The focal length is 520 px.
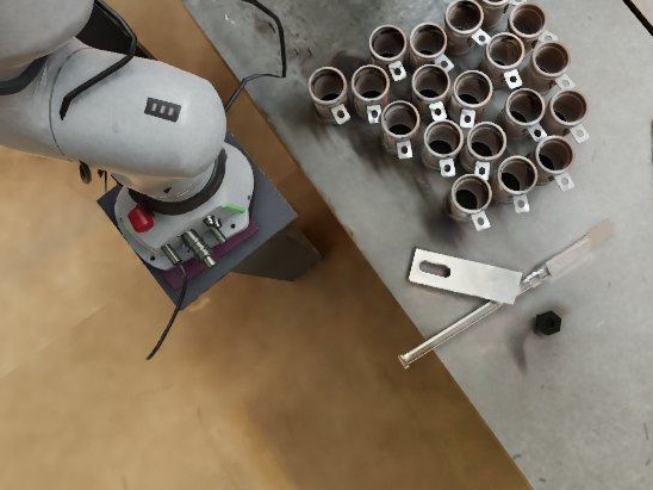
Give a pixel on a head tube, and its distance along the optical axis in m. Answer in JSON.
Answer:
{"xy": [484, 188], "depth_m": 0.731}

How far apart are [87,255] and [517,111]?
5.090ft

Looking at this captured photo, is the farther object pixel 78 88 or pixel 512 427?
pixel 512 427

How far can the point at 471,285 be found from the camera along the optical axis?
77.5cm

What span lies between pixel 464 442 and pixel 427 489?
185 mm

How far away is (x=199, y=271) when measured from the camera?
83.0 centimetres

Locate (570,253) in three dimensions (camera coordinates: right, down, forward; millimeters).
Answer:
(379, 13, 774)

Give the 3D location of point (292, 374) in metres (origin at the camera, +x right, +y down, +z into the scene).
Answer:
(-0.106, 0.424, 1.728)

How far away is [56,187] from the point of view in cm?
189.1

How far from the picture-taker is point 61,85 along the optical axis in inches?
18.00

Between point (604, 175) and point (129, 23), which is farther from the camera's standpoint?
point (129, 23)

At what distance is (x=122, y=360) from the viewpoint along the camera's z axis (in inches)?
70.90

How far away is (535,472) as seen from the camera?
2.474 ft

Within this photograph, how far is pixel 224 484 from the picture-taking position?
1.72 metres

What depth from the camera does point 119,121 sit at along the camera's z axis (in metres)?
0.45

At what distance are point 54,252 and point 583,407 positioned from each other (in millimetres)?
1734

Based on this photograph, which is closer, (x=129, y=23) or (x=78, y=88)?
(x=78, y=88)

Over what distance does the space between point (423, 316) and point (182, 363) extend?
1.19m
